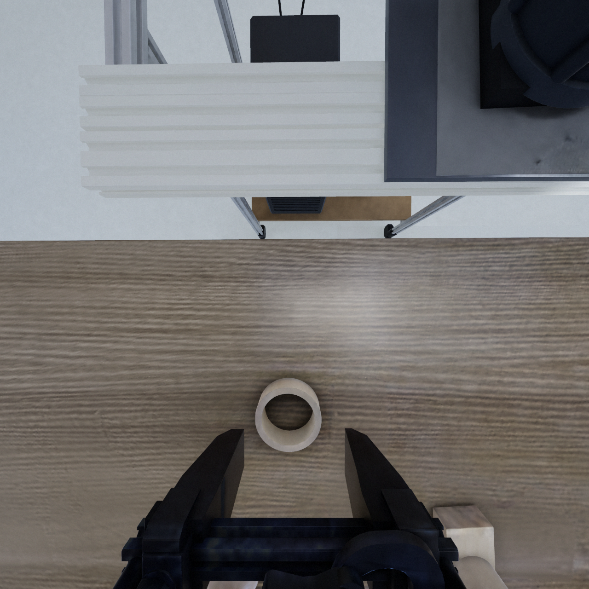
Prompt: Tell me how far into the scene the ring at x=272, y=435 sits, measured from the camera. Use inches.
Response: 5.6

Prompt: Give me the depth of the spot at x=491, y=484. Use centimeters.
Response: 15.3

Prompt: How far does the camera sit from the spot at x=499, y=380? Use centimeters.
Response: 15.1

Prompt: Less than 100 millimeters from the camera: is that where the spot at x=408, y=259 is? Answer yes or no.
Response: No

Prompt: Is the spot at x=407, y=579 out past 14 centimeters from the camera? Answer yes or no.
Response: No

